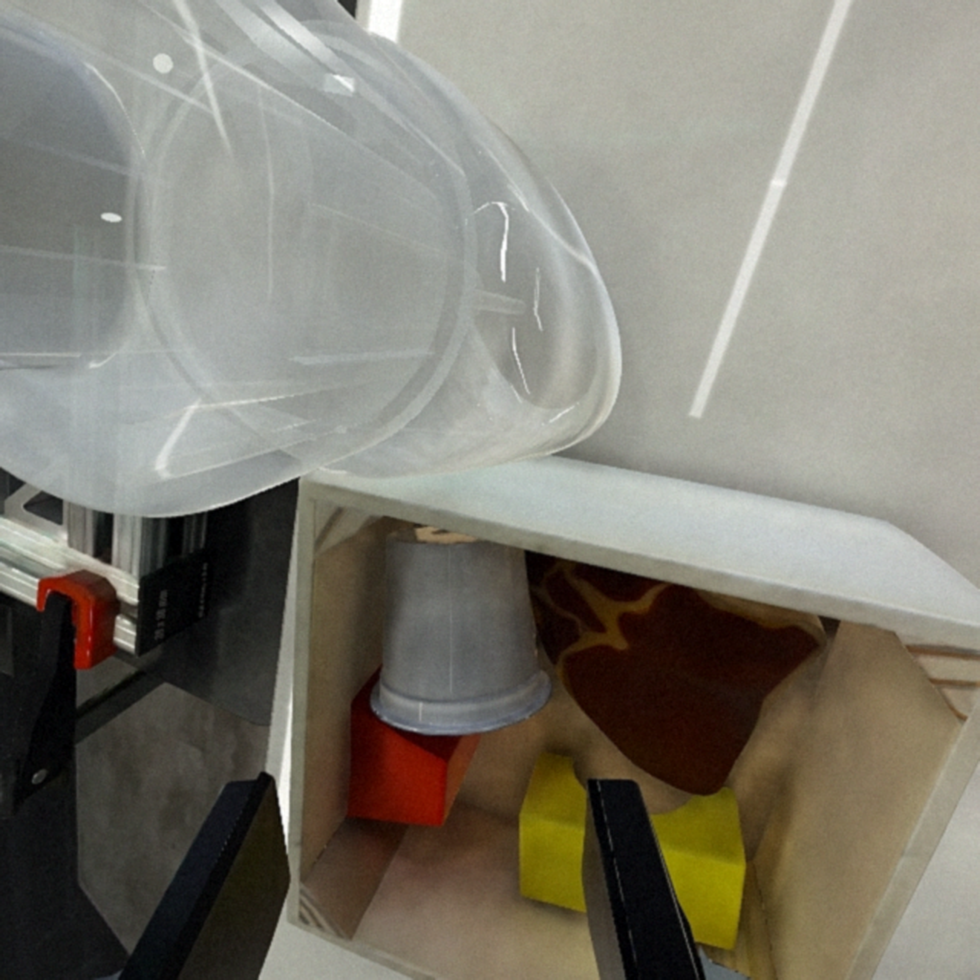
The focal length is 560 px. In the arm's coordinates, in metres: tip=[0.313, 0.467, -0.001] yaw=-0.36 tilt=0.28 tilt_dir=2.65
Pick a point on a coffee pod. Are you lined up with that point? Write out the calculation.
Coffee pod: pixel (454, 648)
Going straight down, the gripper lands at: (517, 635)
Gap right in the image ≈ -0.013 m
Gap up in the image ≈ 0.000 m
Image right, in the arm's axes = (cos(yaw), sin(yaw)) = (cos(-0.36), sin(-0.36)) = (0.936, -0.352)
Image up, in the arm's axes = (-sin(yaw), cos(yaw)) = (0.352, 0.936)
Move = gap right · image right + gap up · image up = -0.013 · (0.936, -0.352) + 0.000 · (0.352, 0.936) = (-0.012, 0.005) m
Target = tip + move = (0.313, 0.467) + (-0.012, 0.005) = (0.301, 0.472) m
Length of the move = √((-0.012)² + 0.005²) = 0.013 m
Lined up (within 0.02 m)? 0.013 < 0.02, so yes
